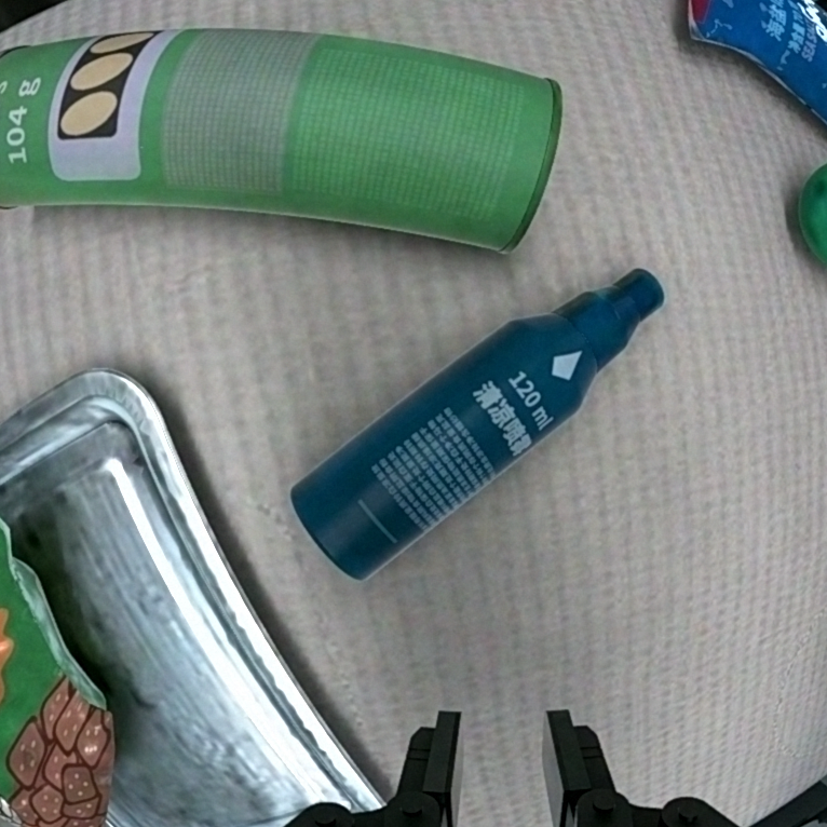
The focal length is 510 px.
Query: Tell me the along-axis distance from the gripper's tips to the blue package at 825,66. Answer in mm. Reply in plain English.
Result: Approximately 87 mm.
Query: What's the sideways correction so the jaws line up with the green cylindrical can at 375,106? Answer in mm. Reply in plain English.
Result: 36 mm to the left to line up with the green cylindrical can at 375,106.
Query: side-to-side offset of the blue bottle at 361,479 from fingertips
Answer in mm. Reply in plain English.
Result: Something like 44 mm to the left.
